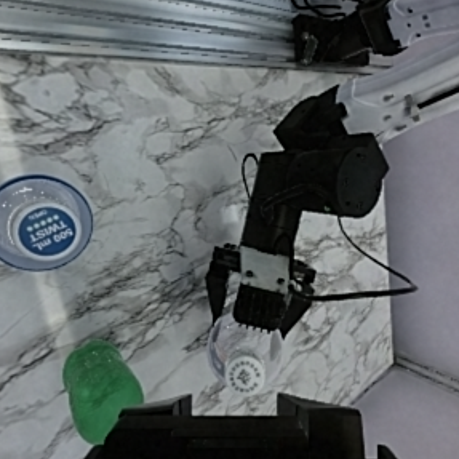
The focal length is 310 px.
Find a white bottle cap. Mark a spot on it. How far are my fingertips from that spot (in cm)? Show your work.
Where the fingertips would meet: pixel (238, 405), depth ≈ 18.8 cm
White bottle cap: pixel (237, 376), depth ≈ 22.4 cm
Ahead = object depth − fingertip depth = 22.4 − 18.8 = 3.6 cm
Right of the fingertips ≈ -0.1 cm
Down from the fingertips ≈ -0.1 cm
Distance = √(ahead² + right² + down²) = √(3.6² + (-0.1)² + (-0.1)²) = 3.6 cm
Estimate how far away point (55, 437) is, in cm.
35.2
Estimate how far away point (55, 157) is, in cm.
33.1
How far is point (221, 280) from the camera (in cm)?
29.7
